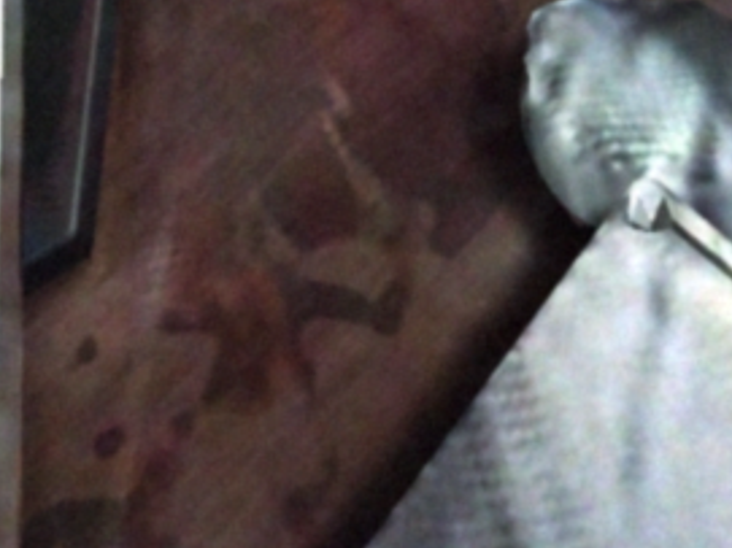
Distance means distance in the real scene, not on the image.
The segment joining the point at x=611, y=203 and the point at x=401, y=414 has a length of 6.9 cm.
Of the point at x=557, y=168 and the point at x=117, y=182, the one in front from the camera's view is the point at x=557, y=168.
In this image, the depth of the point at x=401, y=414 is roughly 24.9 cm.
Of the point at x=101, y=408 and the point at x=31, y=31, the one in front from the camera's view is the point at x=101, y=408.
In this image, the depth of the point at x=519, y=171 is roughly 27.0 cm.
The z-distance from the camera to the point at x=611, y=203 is 24.5 cm.
